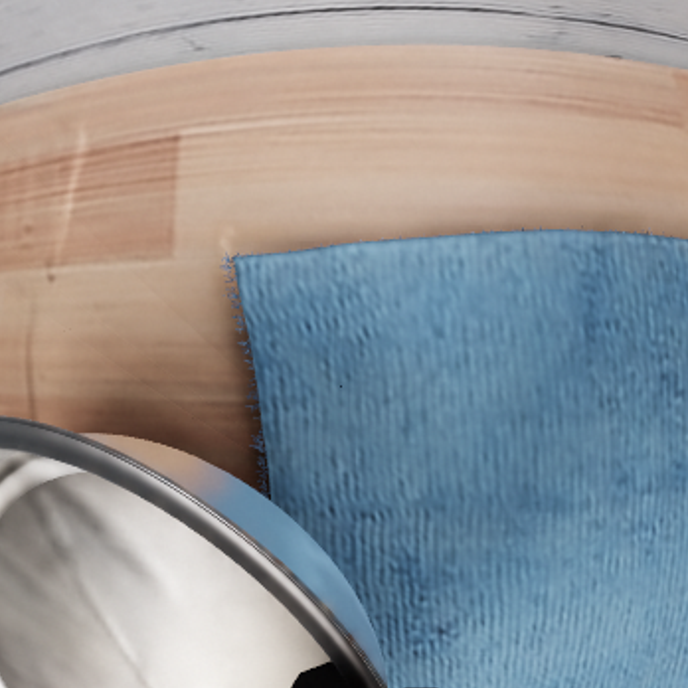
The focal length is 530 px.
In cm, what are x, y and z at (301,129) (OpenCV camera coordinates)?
(-0.9, -4.7, 10.8)

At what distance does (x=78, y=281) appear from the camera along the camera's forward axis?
4.38 inches

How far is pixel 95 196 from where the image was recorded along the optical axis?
0.366 feet

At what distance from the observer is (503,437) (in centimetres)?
9.6

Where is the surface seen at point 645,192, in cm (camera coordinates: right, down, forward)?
(6.8, -3.4, 10.2)

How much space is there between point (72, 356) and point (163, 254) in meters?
0.033

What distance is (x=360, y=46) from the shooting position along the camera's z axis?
0.108 m

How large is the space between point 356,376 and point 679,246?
2.90 inches

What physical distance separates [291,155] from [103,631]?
0.102 metres

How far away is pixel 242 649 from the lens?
0.076 m

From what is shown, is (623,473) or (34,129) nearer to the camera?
(623,473)

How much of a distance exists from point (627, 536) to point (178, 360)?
10.2cm

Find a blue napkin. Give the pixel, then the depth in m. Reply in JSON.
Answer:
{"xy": [522, 392], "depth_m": 0.096}

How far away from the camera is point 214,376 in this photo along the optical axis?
0.354 feet

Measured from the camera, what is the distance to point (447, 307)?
98mm

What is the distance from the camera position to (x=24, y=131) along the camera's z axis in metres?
0.114
